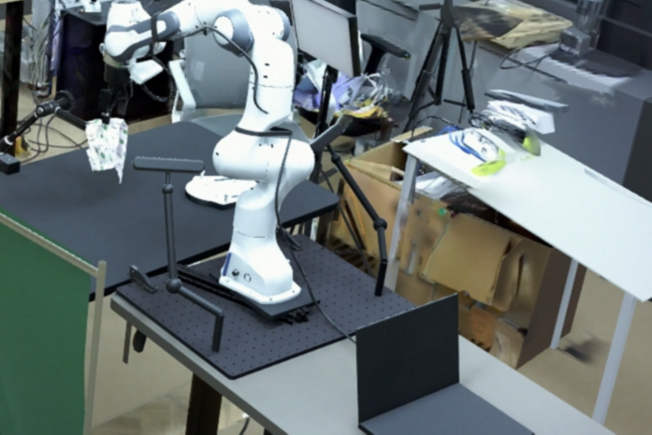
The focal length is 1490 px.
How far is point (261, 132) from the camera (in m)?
3.672
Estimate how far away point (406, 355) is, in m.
3.480
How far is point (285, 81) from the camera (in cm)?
365.8
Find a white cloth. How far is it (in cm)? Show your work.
Location: (108, 143)
Edges: (86, 150), (125, 150)
Span in pixels = 125 - 86 = 39 px
Physical span ~ 10.7 cm
Distance = focal length * physical span / span in pixels = 1490 * 10.7 / 39 = 408.8 cm
